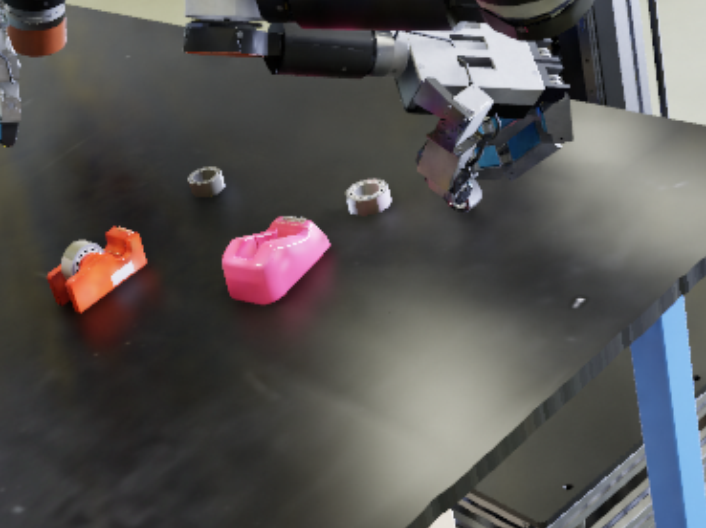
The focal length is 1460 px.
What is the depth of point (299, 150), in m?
1.530
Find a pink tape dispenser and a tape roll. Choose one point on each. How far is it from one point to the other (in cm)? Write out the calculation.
Pink tape dispenser: pixel (243, 261), depth ≈ 128.7 cm
Tape roll: pixel (360, 198), depth ≈ 137.8 cm
Offset across the image ≈ 12.9 cm
Depth offset = 137.8 − 128.7 = 9.1 cm
Total distance = √(offset across the image² + depth offset²) = √(12.9² + 9.1²) = 15.8 cm
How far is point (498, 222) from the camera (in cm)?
130.7
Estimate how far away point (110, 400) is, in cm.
123.5
